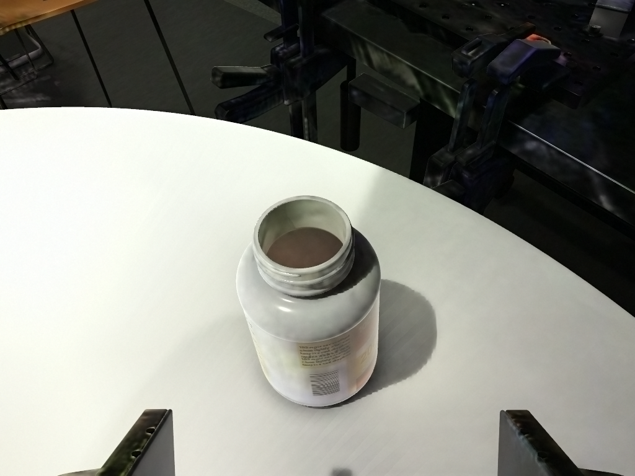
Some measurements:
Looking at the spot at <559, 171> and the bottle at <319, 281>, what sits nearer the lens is the bottle at <319, 281>.
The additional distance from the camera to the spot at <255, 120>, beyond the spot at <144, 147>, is 1619 mm.
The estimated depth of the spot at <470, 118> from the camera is 453 mm.
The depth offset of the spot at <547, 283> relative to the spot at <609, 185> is -95 mm.
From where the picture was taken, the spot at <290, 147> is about 369 mm away.
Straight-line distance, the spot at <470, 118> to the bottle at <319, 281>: 304 mm.
